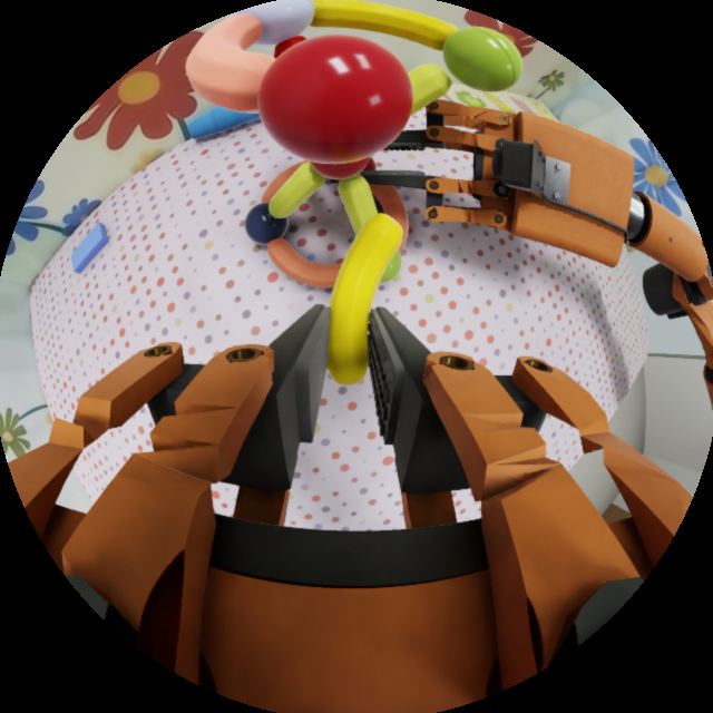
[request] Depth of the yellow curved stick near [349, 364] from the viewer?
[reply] 9.3 cm
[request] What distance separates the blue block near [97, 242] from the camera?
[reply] 15.1 cm
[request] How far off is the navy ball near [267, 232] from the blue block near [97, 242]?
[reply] 22.7 cm
